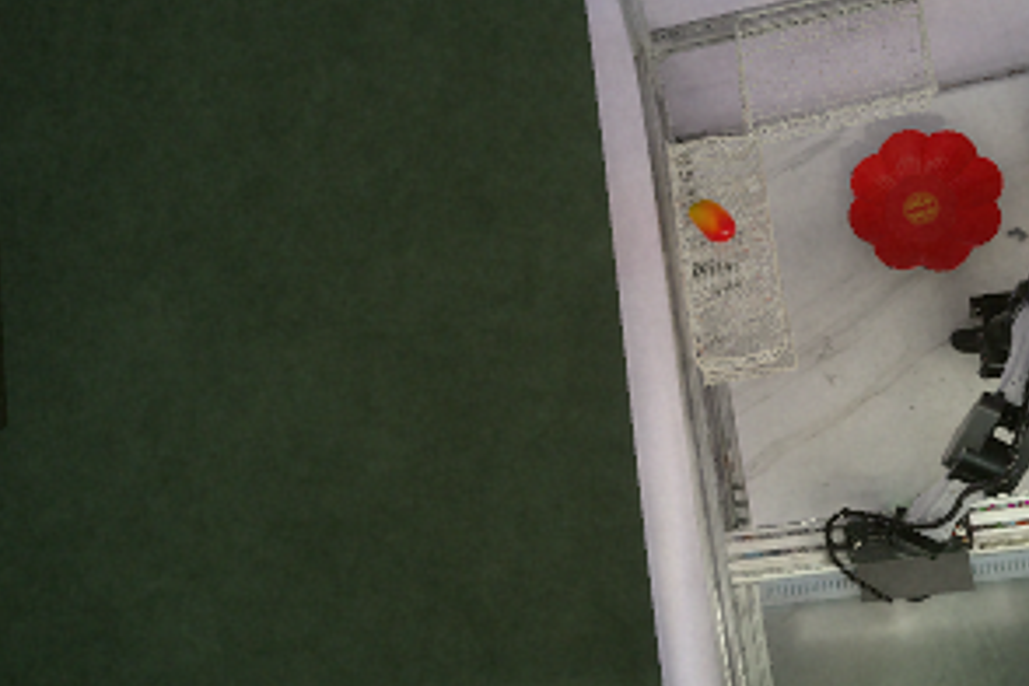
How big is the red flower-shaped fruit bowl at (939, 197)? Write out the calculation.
Real size ≈ 23.0 cm
Edges: (854, 194), (996, 205)
Size in the image = sqrt((996 - 854)^2 + (205 - 194)^2) = 142 px
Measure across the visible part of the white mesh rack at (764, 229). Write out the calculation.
Real size ≈ 14.1 cm
Edges: (679, 264), (776, 249)
Size in the image = sqrt((776 - 679)^2 + (264 - 249)^2) = 98 px
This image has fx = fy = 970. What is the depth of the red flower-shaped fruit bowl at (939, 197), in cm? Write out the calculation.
Depth = focal length * real size / size in the image = 970 * 23.0 / 142 = 157.1 cm
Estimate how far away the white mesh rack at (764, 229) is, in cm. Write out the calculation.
Depth = focal length * real size / size in the image = 970 * 14.1 / 98 = 139.6 cm
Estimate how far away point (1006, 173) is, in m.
1.66
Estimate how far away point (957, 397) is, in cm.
163.7
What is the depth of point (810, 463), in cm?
167.6
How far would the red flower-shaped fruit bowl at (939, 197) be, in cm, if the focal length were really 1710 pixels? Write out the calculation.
Depth = focal length * real size / size in the image = 1710 * 23.0 / 142 = 277.0 cm
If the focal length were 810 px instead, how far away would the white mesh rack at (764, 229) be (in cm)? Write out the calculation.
Depth = focal length * real size / size in the image = 810 * 14.1 / 98 = 116.5 cm
